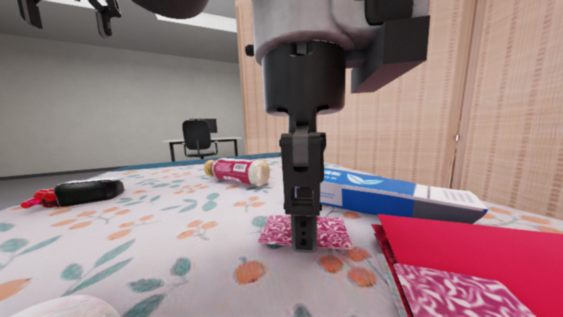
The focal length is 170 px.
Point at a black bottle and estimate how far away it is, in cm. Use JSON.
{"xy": [64, 198], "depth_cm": 29.2}
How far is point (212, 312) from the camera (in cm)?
11.4
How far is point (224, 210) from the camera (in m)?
0.26
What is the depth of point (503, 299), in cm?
9.4
